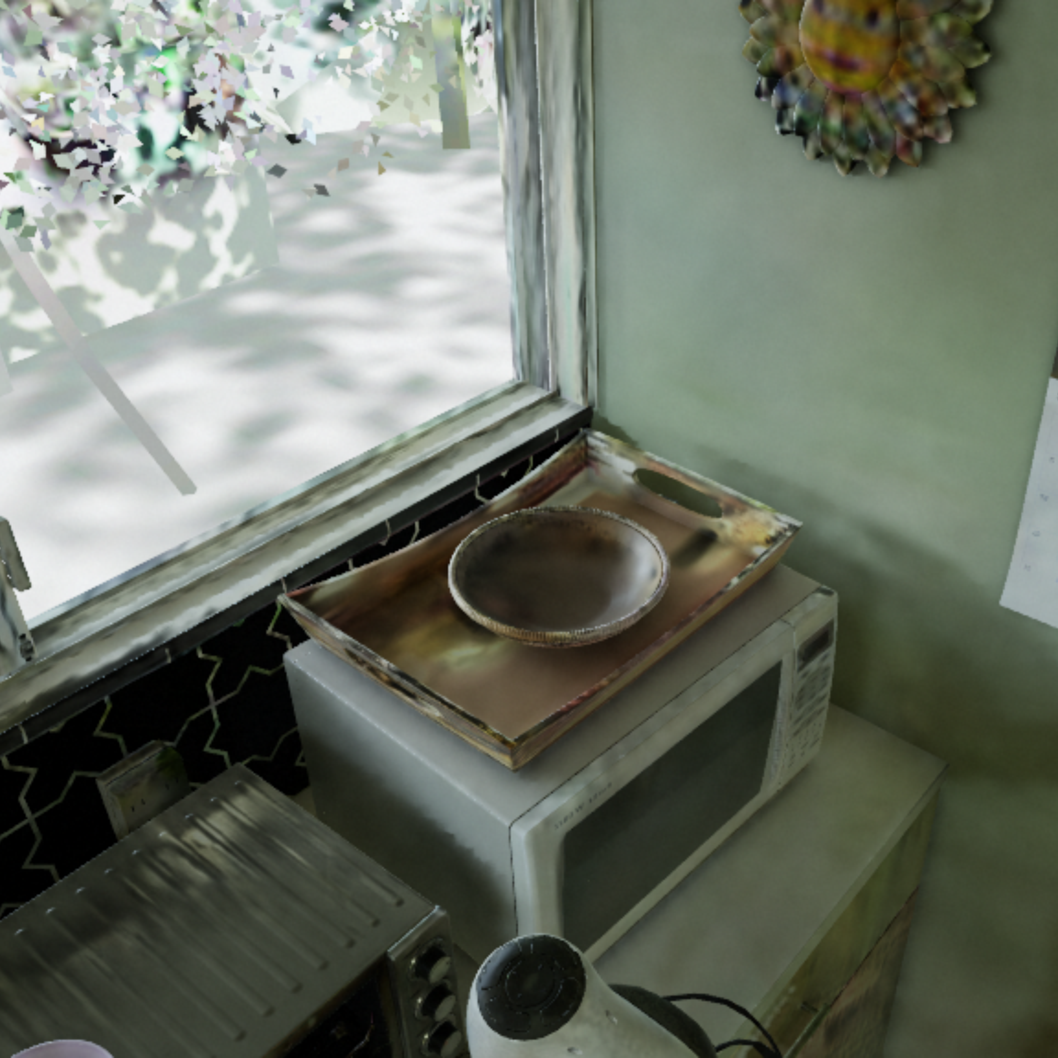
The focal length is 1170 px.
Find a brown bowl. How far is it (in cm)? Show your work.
Pixel: (513, 570)
Opposite edges: (448, 576), (669, 576)
Apparent span = 669 - 448 = 221 px
Real span ~ 24.9 cm
Depth = focal length * real span / apparent span = 1170 * 24.9 / 221 = 131.8 cm
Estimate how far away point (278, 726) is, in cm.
145.2
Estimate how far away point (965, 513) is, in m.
1.415
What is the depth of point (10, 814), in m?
1.187
